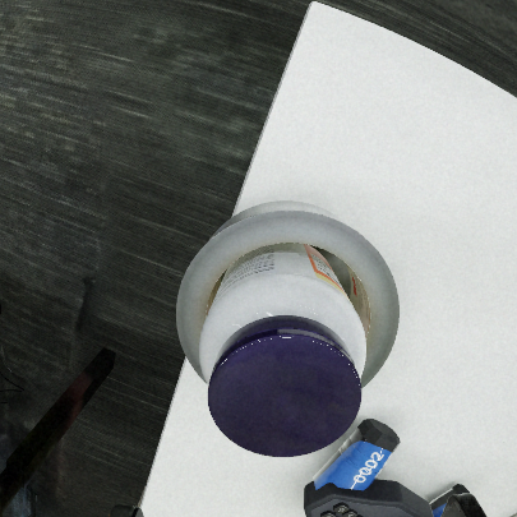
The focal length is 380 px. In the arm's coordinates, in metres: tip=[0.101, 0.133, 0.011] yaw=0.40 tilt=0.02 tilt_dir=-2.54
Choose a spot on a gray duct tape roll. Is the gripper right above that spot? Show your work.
Gray duct tape roll: at (243, 240)
Spot straight below the gripper: (289, 427)
Error right in the picture ≈ -0.020 m
Error up in the picture ≈ 0.064 m
Picture right, in the arm's axes = (cos(yaw), sin(yaw)) = (cos(0.40), sin(0.40)) = (0.921, 0.389)
Picture up, in the arm's axes = (-sin(yaw), cos(yaw)) = (-0.389, 0.921)
Move = error right * picture right + error up * picture up = -0.020 * (0.921, 0.389) + 0.064 * (-0.389, 0.921) = (-0.043, 0.051) m
Goal = tip + move = (0.101, 0.133) + (-0.043, 0.051) = (0.058, 0.184) m
Distance to move = sqrt((-0.043)^2 + 0.051^2) = 0.067 m
Lined up (within 0.02 m)? 0.067 >= 0.02, so no
